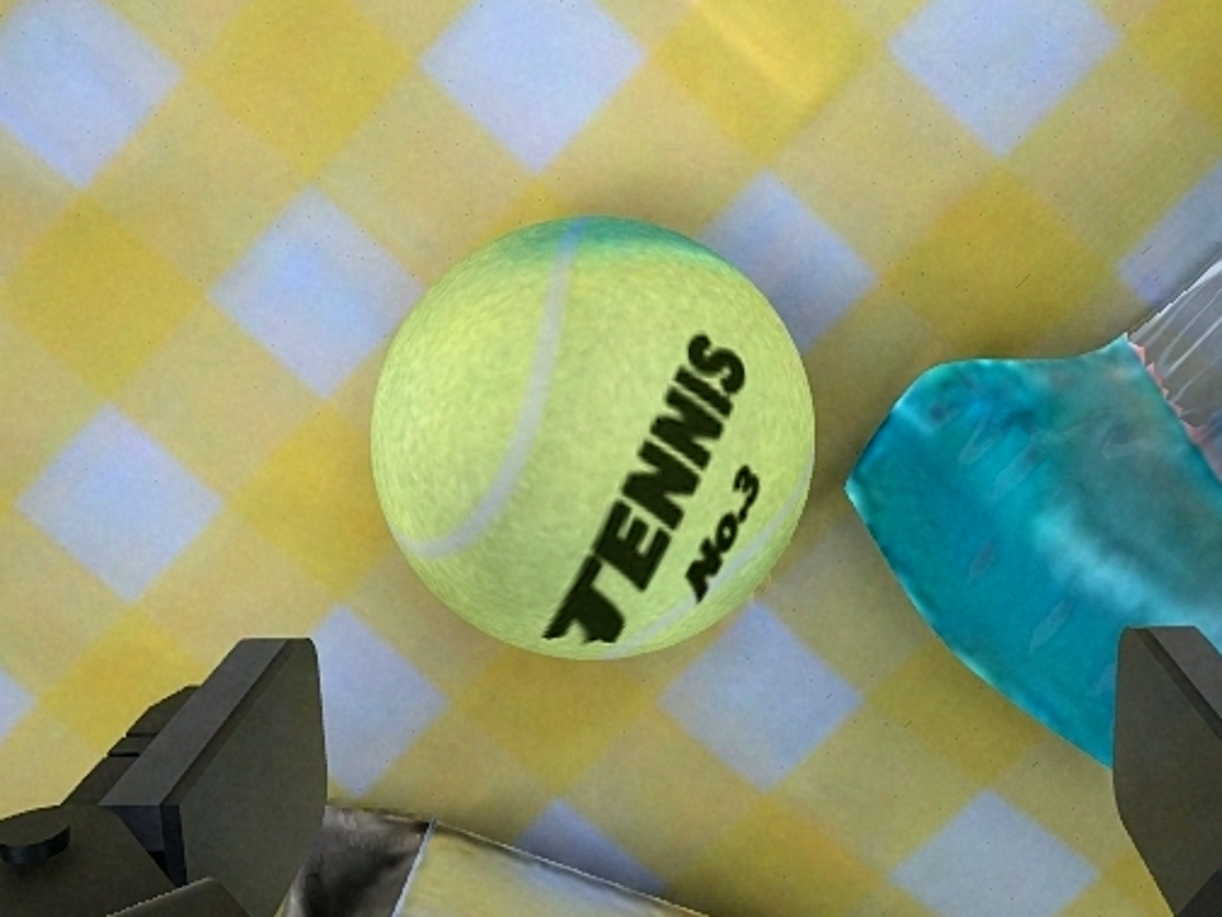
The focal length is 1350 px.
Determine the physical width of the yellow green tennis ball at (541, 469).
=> About 6.2 cm.
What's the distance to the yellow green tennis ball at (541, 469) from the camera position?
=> 17.1 cm or so.
